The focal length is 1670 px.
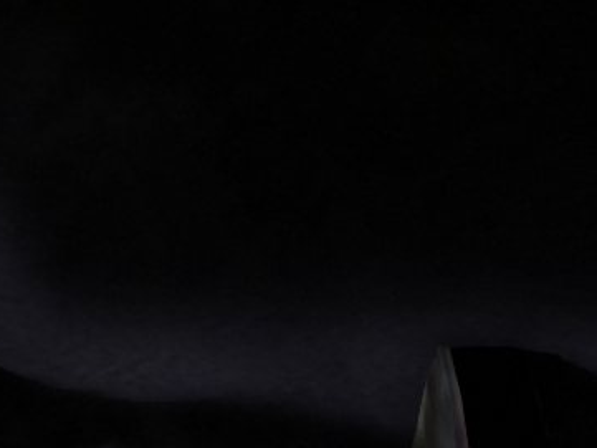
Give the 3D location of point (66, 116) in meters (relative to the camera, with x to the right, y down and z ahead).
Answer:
(-0.015, -0.007, 0.110)

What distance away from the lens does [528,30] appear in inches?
4.21

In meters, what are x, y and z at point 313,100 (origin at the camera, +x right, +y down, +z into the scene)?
(0.001, -0.008, 0.109)

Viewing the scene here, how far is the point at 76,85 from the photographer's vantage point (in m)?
0.107

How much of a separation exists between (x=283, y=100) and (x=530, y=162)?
0.060 feet

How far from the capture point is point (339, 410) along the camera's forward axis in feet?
0.471

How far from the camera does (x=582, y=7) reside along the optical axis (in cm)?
10.7

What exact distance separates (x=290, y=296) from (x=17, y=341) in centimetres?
2.3

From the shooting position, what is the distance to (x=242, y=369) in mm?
137

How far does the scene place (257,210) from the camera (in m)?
0.118

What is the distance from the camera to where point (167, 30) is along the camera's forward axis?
0.103 m

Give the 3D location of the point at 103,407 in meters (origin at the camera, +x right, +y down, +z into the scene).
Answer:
(-0.017, 0.016, 0.143)

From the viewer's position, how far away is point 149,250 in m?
0.122

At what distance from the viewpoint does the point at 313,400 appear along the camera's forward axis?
0.143 metres
